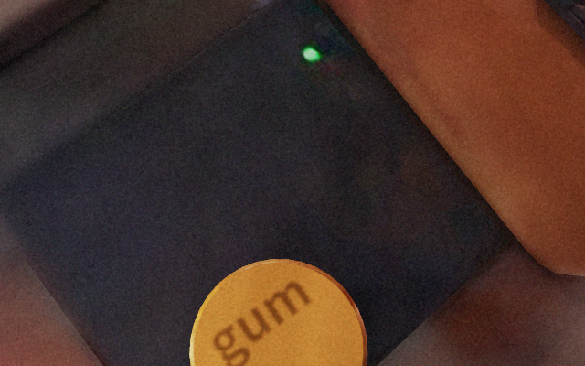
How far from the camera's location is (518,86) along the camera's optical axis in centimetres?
21.6

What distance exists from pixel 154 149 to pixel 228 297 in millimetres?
140

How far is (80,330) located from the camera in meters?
0.293

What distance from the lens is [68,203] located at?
0.315 metres

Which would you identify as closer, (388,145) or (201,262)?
(201,262)

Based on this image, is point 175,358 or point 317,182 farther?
point 317,182

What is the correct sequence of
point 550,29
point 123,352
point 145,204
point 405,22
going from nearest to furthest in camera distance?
point 550,29
point 405,22
point 123,352
point 145,204

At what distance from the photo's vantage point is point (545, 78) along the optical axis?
0.651 ft

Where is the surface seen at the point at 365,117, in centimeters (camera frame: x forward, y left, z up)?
(33.5, -4.3, 3.8)

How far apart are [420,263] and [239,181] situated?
10.9cm

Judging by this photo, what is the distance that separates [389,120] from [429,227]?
6.7 cm

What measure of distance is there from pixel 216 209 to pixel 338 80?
108 mm

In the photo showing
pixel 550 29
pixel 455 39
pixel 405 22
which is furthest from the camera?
pixel 405 22

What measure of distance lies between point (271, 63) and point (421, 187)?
0.117 meters

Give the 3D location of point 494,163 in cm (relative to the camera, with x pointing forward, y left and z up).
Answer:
(27.8, -9.9, 1.0)

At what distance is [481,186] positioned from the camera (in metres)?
0.313

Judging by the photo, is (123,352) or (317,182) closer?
(123,352)

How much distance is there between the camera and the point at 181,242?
309 millimetres

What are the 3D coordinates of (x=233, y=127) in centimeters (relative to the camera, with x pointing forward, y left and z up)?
(33.1, 3.4, 3.2)

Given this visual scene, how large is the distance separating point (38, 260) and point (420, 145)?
221mm

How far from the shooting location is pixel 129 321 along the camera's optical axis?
29.5cm

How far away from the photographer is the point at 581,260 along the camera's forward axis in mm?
262

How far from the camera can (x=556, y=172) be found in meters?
0.232
